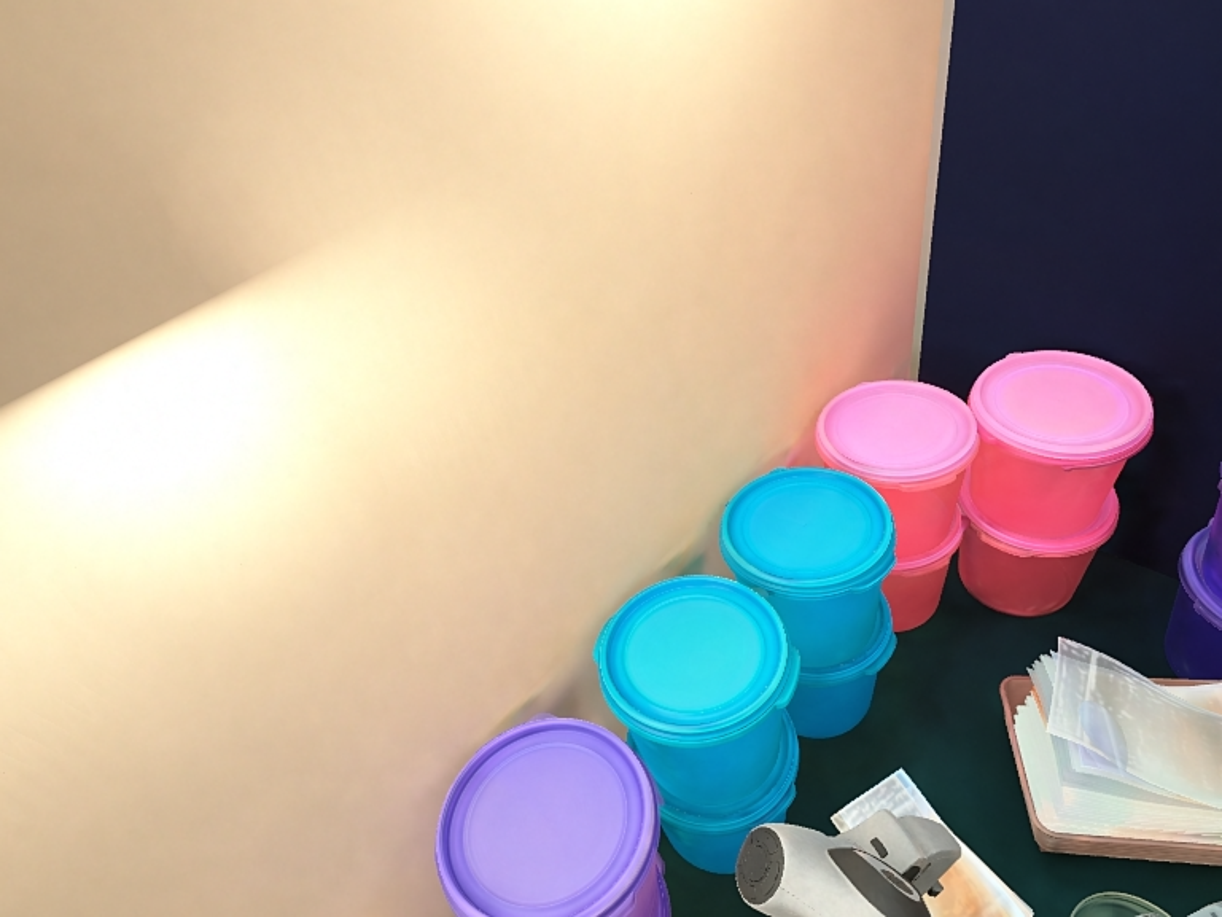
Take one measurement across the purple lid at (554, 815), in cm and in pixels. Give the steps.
True size: about 20.8 cm
Edge pixels: (439, 815), (657, 815)
Size in the image = 657 - 439 = 218 px
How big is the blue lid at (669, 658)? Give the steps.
True size: about 20.6 cm
Edge pixels: (598, 658), (790, 658)
Size in the image = 790 - 598 = 192 px
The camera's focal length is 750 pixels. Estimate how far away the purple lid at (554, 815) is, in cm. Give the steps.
Distance = focal length * true size / size in the image = 750 * 20.8 / 218 = 71.6 cm
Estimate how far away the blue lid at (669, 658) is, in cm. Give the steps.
Distance = focal length * true size / size in the image = 750 * 20.6 / 192 = 80.5 cm
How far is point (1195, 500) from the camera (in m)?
1.082
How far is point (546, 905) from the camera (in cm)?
64.0
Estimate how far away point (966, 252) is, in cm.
111.3
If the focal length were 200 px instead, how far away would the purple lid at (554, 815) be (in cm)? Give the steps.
Distance = focal length * true size / size in the image = 200 * 20.8 / 218 = 19.1 cm
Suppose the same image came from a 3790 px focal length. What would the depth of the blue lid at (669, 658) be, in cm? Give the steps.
Distance = focal length * true size / size in the image = 3790 * 20.6 / 192 = 406.6 cm
